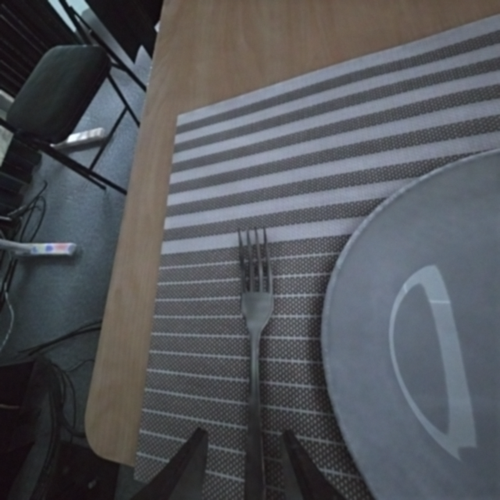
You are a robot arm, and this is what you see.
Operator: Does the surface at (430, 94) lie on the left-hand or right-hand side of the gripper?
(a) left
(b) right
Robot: b
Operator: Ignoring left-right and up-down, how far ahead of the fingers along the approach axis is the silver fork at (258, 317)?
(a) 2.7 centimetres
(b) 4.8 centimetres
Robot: b
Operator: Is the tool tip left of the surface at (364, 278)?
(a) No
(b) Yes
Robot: b
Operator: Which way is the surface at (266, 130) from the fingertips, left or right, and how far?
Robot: 1.8 centimetres to the right
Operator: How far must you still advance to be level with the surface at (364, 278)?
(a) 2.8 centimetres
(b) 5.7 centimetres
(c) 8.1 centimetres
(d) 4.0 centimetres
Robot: d
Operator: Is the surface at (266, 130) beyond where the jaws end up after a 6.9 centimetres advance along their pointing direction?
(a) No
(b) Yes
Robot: b
